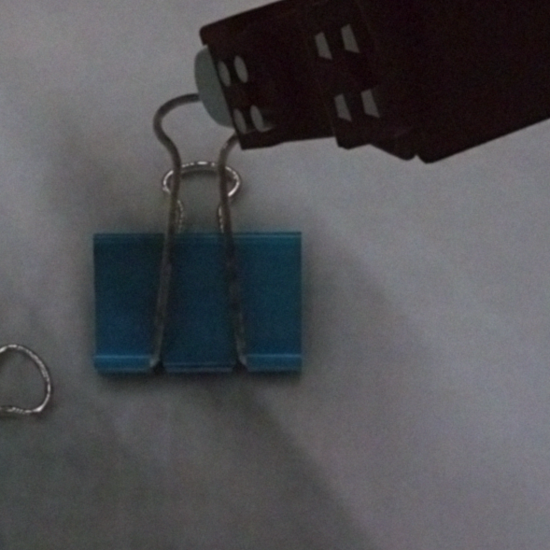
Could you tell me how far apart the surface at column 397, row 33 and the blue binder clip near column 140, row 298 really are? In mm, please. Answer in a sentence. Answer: The actual distance between the surface at column 397, row 33 and the blue binder clip near column 140, row 298 is close to 142 mm.
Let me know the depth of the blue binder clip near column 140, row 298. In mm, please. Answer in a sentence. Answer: The blue binder clip near column 140, row 298 sits 288 mm from the camera.
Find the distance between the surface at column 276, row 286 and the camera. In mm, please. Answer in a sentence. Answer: As far as I can tell, the surface at column 276, row 286 is 287 mm from the camera.
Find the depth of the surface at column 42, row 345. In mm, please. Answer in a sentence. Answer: The surface at column 42, row 345 has a depth from the camera of 296 mm.
